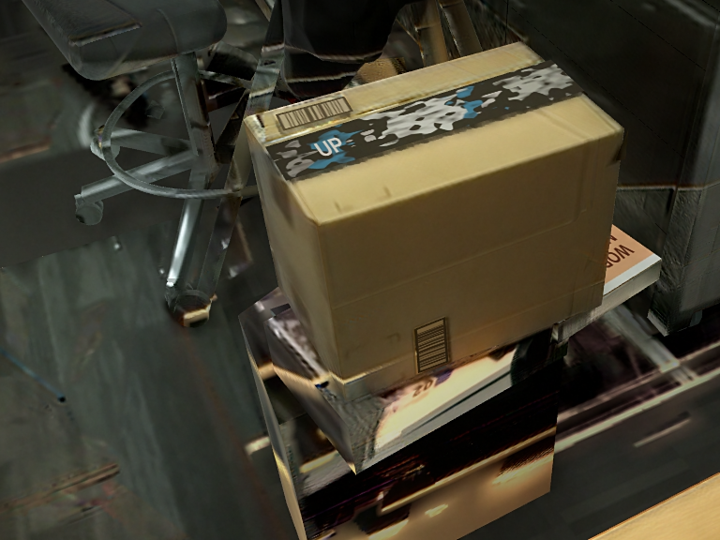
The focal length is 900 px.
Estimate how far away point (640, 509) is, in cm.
149.2
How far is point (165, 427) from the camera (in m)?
1.684
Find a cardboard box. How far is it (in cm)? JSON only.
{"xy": [456, 264], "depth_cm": 92.6}
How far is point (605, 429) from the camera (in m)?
1.614
